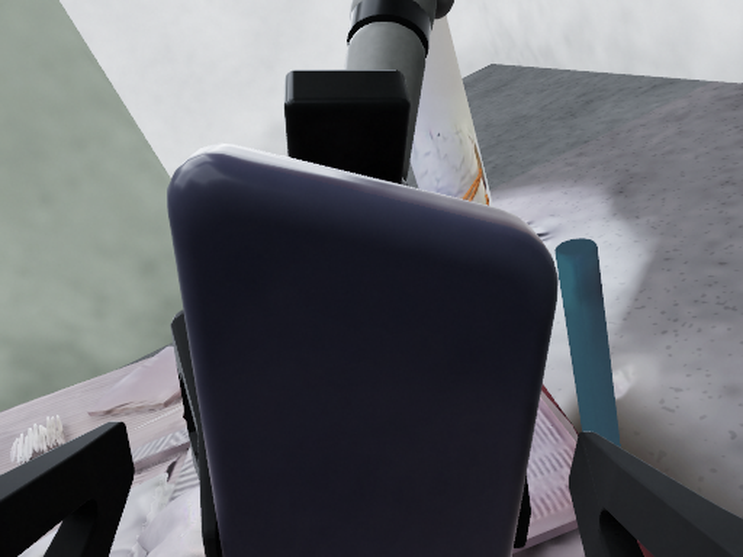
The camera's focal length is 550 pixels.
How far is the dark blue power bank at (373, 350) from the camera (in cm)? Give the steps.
Real span ≈ 7.5 cm
Opposite edges: (190, 350), (548, 350)
Span in pixels = 548 − 190 = 358 px
Distance = focal length × real span ÷ span in pixels = 550 × 7.5 ÷ 358 = 11.5 cm
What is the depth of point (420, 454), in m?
0.13
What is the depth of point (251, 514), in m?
0.14
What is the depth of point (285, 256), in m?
0.11
